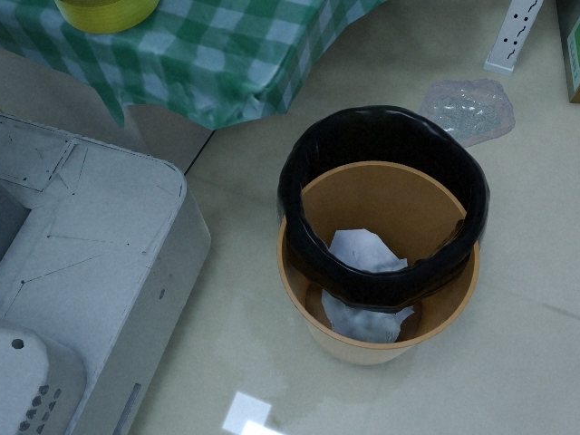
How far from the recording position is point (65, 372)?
60.3 centimetres

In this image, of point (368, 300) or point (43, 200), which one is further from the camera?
point (43, 200)

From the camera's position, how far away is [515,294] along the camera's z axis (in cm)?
91.9

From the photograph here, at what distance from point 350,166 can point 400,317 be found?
8.50 inches

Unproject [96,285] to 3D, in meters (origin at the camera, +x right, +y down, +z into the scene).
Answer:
(-0.241, 0.084, 0.708)

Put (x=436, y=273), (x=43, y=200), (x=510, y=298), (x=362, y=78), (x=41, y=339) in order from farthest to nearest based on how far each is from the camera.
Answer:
(x=362, y=78) → (x=510, y=298) → (x=43, y=200) → (x=436, y=273) → (x=41, y=339)

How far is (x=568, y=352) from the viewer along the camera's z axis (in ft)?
2.87

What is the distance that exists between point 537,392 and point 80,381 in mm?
658

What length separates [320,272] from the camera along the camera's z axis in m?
0.70

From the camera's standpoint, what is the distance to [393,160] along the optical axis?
2.773ft

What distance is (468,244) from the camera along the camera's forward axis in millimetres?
685

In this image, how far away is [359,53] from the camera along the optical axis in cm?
115.0

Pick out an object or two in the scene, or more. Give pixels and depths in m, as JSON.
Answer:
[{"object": "white shelf rack", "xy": [515, 27], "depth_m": 1.003}]

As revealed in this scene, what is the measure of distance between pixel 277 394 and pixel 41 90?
600 mm

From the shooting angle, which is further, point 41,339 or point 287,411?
point 287,411

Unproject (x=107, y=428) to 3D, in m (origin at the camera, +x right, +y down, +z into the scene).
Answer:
(-0.235, 0.271, 0.729)

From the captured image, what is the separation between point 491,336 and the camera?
0.89 meters

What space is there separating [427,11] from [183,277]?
2.553ft
